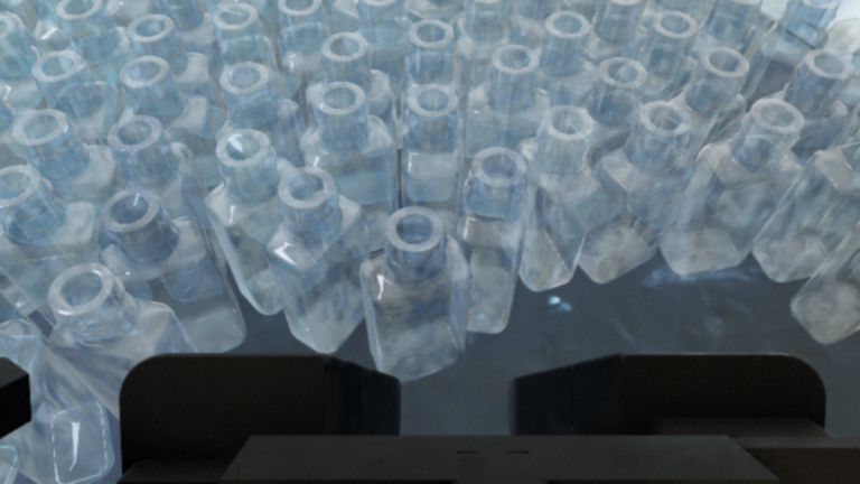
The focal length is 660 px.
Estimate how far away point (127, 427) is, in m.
0.093
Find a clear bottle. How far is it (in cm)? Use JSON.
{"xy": [411, 345], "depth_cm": 22.9}
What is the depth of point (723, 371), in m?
0.092
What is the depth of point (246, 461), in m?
0.061
